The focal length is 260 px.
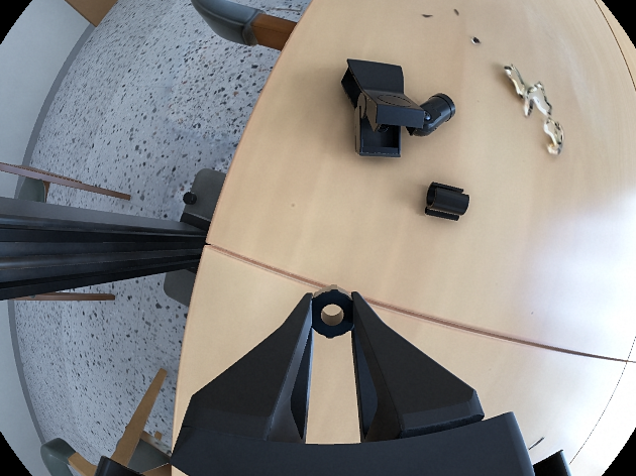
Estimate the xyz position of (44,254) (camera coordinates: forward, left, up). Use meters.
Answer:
(0.186, 0.339, -0.021)

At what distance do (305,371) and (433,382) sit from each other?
2.34 inches

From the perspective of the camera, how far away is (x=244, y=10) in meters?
0.24

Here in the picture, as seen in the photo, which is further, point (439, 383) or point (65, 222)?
point (65, 222)

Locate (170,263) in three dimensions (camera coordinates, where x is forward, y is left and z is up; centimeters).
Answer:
(50.1, 32.8, -5.7)

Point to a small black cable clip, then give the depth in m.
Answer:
[451, 200], 0.149 m

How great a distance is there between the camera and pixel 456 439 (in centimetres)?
3.2

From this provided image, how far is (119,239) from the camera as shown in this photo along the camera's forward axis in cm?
31.5

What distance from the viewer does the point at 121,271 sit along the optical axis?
0.34 m

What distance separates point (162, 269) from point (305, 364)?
0.48 metres

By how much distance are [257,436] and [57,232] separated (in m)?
0.34

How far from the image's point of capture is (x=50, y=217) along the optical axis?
0.19 m

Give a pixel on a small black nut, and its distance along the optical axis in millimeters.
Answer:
(321, 322), 103 millimeters

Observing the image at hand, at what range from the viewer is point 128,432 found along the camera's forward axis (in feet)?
1.70

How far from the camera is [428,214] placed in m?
0.16

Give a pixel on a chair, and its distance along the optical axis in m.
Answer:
[34,187], 0.530 m

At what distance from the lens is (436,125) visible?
5.76 inches

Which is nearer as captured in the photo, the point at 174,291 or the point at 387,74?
the point at 387,74

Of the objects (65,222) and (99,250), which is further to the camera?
(99,250)

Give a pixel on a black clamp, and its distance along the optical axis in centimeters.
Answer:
(381, 133), 16.3 centimeters

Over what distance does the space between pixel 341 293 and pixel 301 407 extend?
49 mm
